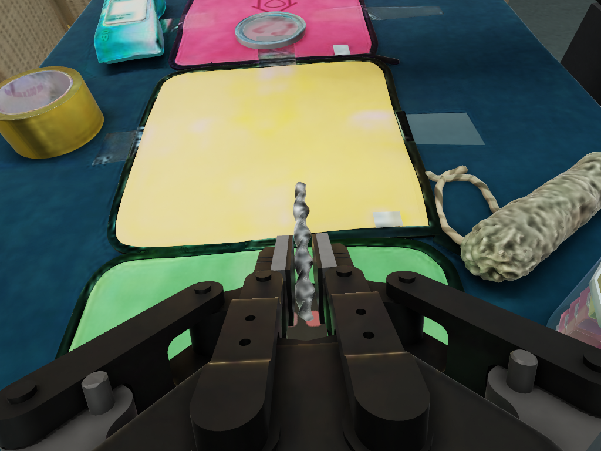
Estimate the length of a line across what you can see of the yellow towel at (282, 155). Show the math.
Actual size ≈ 34.1 cm
Opposite edges: (96, 154), (420, 156)
Size in the image = √((420 − 96)² + (156 − 154)²) = 324 px
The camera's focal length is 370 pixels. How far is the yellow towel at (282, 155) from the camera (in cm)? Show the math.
Distance from the camera = focal length × actual size / size in the image = 370 × 34.1 / 324 = 38.9 cm
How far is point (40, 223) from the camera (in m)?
0.341
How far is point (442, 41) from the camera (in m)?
0.507
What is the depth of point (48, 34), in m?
1.215
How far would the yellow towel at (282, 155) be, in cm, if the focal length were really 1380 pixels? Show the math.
Distance from the camera = focal length × actual size / size in the image = 1380 × 34.1 / 324 = 145.2 cm
